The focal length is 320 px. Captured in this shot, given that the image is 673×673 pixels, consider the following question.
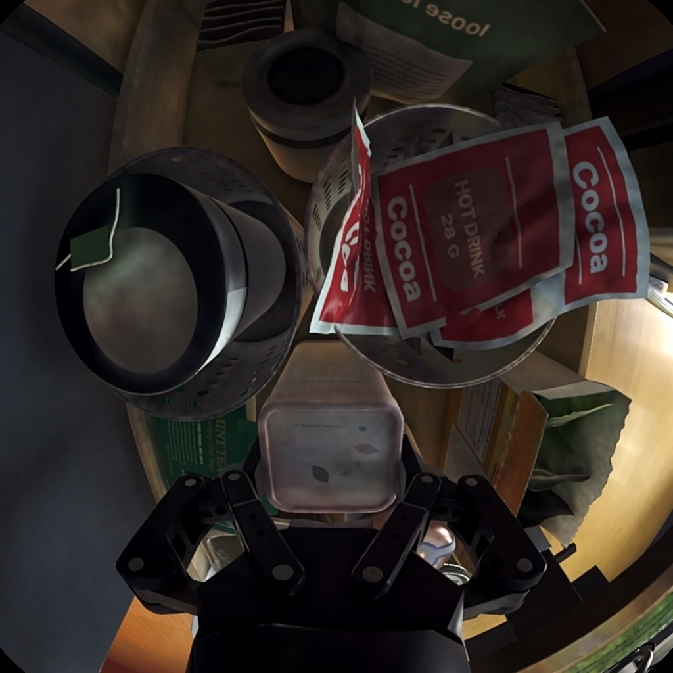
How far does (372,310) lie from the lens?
5.16 inches

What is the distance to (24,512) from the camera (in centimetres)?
8.9

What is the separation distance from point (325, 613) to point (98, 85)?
32.4cm

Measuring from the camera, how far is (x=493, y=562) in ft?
0.246

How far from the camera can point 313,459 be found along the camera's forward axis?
13.9cm

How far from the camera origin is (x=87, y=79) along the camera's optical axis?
0.393 feet

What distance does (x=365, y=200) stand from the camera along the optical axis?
122mm

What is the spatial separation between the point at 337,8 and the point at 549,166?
115mm

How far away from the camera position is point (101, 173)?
15.4 centimetres

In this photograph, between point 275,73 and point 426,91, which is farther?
point 426,91

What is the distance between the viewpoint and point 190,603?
65 millimetres

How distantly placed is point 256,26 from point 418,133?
16.0cm

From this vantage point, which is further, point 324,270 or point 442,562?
point 324,270

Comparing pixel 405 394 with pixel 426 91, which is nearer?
pixel 426 91

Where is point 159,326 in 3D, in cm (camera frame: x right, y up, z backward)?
(-6.5, 0.4, -10.4)

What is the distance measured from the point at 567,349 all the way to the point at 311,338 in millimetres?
206

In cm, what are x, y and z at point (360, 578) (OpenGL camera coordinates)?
(0.7, -6.8, -7.0)
